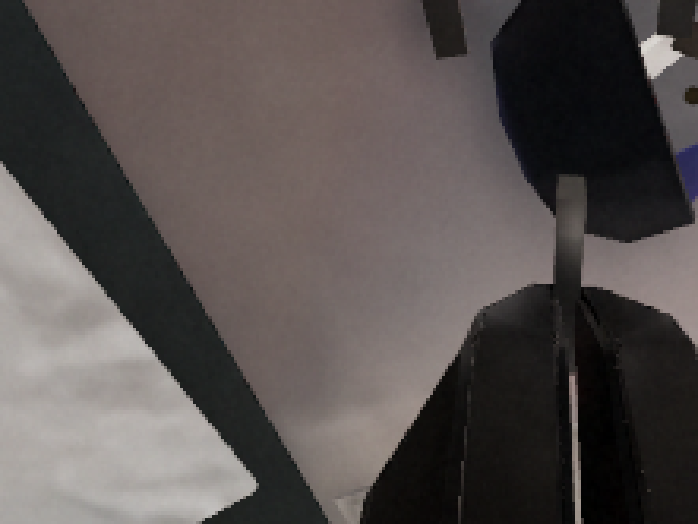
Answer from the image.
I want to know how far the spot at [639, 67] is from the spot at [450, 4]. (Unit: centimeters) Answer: 4
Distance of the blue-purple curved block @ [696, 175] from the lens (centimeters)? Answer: 16
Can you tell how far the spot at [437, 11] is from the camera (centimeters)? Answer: 16
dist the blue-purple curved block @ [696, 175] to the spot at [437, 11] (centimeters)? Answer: 6
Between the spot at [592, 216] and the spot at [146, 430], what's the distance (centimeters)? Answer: 12
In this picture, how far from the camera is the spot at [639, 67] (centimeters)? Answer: 15
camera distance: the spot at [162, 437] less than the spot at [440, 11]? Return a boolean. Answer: False
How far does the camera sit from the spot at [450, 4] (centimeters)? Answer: 15
